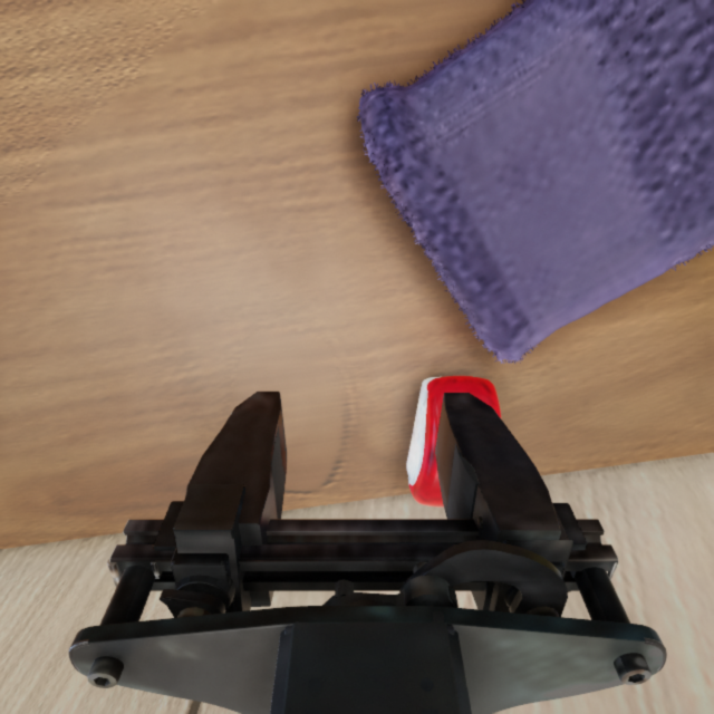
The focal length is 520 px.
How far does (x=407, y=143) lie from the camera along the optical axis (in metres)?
0.141

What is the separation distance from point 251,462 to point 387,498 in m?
0.138

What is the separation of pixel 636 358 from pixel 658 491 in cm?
6.4

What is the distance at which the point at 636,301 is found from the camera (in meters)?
0.192

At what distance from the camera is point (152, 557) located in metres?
0.101

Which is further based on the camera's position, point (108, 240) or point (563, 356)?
point (563, 356)

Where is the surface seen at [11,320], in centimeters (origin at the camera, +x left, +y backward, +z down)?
(11.9, -17.8, -1.2)

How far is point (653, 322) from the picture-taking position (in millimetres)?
198

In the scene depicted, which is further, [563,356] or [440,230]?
[563,356]

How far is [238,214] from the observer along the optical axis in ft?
0.537

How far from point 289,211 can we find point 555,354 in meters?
0.115

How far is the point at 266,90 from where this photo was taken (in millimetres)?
145

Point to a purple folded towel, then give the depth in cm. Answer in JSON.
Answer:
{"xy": [591, 154], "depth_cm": 14.6}

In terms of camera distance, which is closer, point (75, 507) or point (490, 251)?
point (490, 251)

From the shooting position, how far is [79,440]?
0.209m

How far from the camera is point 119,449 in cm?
21.3

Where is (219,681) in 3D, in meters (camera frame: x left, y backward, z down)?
(0.024, -0.092, 0.057)

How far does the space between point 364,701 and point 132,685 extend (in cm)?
4.7
